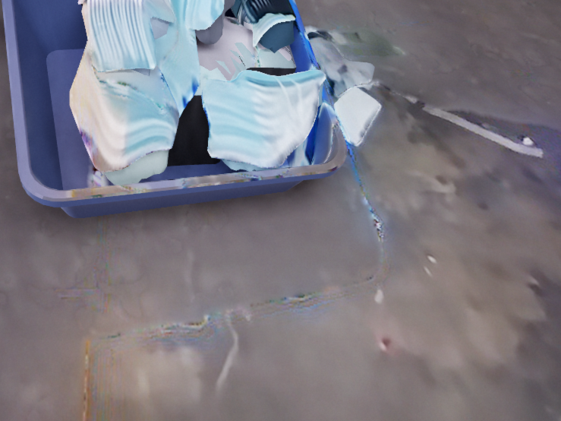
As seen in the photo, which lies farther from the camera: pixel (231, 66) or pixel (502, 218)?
Seen from the camera, of pixel (231, 66) and pixel (502, 218) the further one is pixel (502, 218).
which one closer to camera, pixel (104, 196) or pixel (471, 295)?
For pixel (104, 196) versus pixel (471, 295), closer to the camera is pixel (104, 196).
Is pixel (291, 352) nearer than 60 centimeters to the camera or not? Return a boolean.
False
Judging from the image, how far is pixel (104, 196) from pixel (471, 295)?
Pixel (104, 196) and pixel (471, 295) sit about 85 centimeters from each other.
